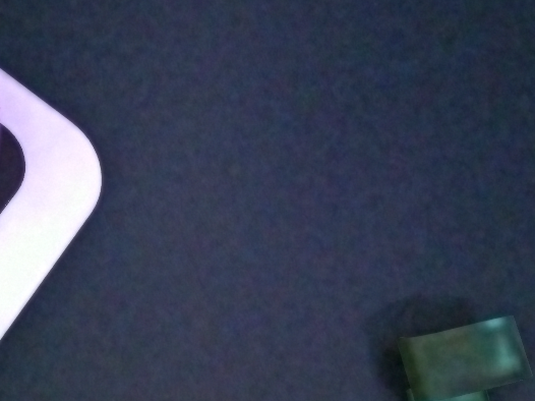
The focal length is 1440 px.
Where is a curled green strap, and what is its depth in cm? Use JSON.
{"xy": [458, 384], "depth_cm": 44.6}
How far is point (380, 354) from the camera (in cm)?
46.9
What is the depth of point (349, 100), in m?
0.498
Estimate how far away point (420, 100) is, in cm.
50.8
